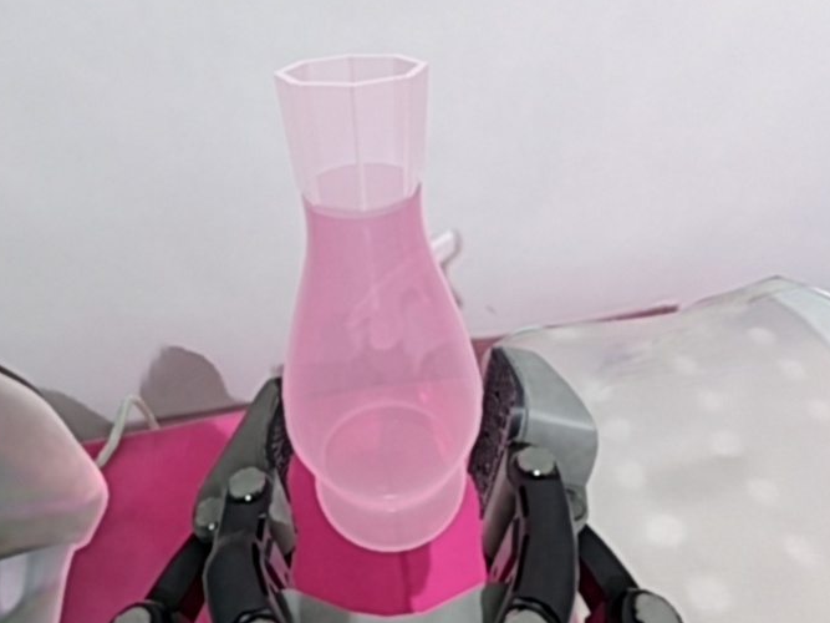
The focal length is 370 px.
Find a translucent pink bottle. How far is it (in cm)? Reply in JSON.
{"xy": [356, 142], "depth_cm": 5.5}
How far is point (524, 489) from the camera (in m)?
0.077
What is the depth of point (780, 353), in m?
0.199
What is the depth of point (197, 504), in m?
0.089
